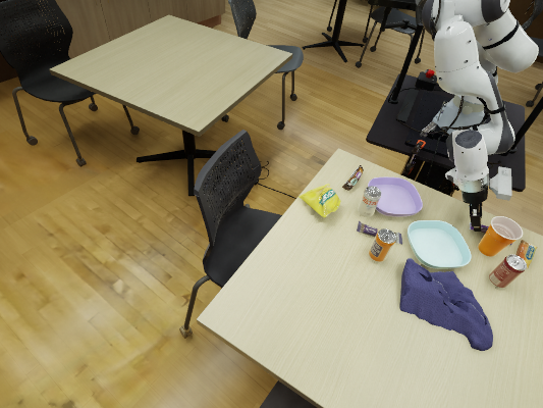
How far away does the dark gray chair at pixel [225, 245] sit from the point where this was shot (m)? Roughly is fine. Digits only. Answer: 1.5
nearer the camera? the orange soda can at pixel [376, 252] or pixel [542, 198] Answer: orange soda can at pixel [376, 252]
How far apart are the orange soda can at pixel [376, 252] and the yellow snack bag at pixel [328, 201] in real space, point to point (m)? Roughly is fine. Digits only. Answer: 0.2
